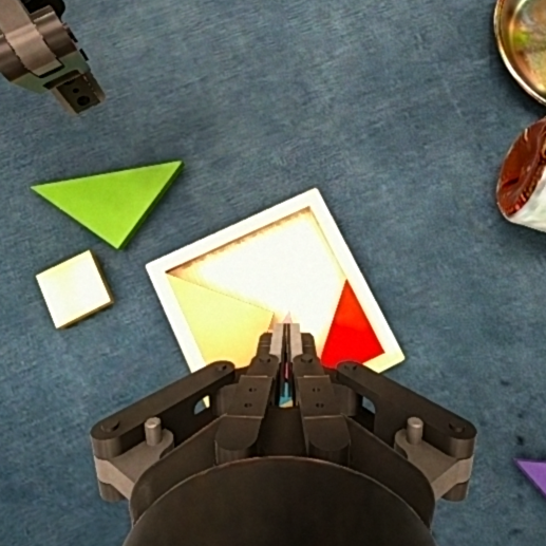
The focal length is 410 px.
In this picture, how far from the camera is the bottle @ column 541, row 182? 8.2 inches
Of pixel column 80, row 95 and pixel column 357, row 363, which lies nearer to the camera? Pixel column 357, row 363
Distance of pixel column 251, row 318 from the lens? 9.5 inches
How far is pixel column 312, row 494 from me, looking through this camera? 2.9 inches
Find the real distance, not the image one, between the bottle @ column 541, row 182 and pixel column 357, row 363. 5.6 inches
How far into the scene is pixel column 308, row 444, counting from the camera? 4.5 inches
Let me know the depth of pixel column 371, row 373. 6.3 inches
Determine whether pixel column 460, row 431 is positioned at a distance of less than 7 inches from the camera. Yes
